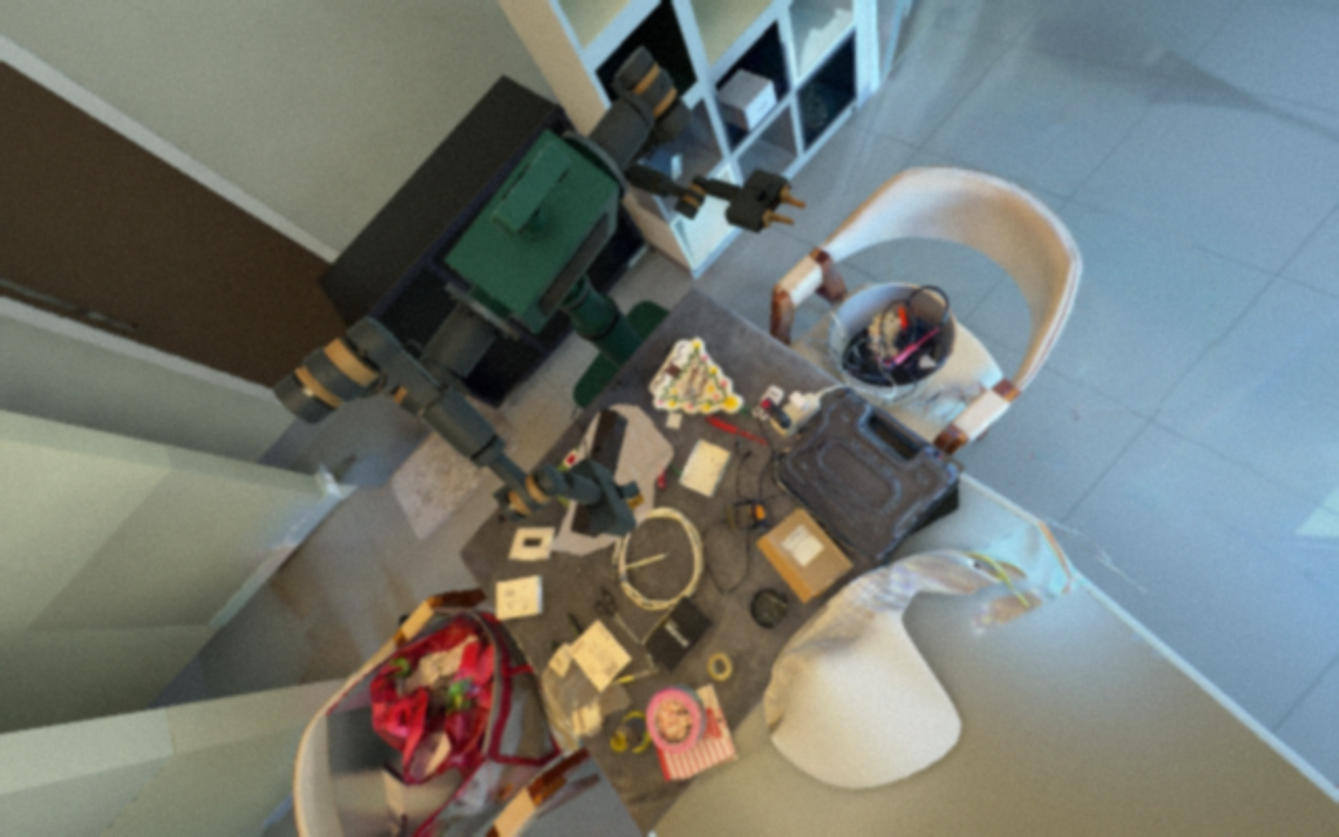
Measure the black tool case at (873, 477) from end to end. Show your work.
True span: about 26.5 cm
Edge pixels: (811, 422), (922, 521)
Apparent span = sqrt((922 - 811)^2 + (521 - 422)^2) = 149 px
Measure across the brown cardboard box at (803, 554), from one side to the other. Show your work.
True span: about 11.8 cm
Edge pixels: (780, 574), (827, 535)
Apparent span = sqrt((827 - 780)^2 + (574 - 535)^2) = 61 px
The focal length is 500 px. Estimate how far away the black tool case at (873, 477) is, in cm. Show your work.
Depth = focal length * true span / apparent span = 500 * 26.5 / 149 = 88.9 cm
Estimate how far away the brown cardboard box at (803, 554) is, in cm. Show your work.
Depth = focal length * true span / apparent span = 500 * 11.8 / 61 = 96.7 cm
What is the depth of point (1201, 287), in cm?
152.5
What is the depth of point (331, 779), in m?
1.15
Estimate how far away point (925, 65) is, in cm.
213.7
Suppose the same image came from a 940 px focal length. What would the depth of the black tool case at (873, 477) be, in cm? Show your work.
Depth = focal length * true span / apparent span = 940 * 26.5 / 149 = 167.2 cm
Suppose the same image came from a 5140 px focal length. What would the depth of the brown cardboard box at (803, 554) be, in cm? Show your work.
Depth = focal length * true span / apparent span = 5140 * 11.8 / 61 = 994.3 cm
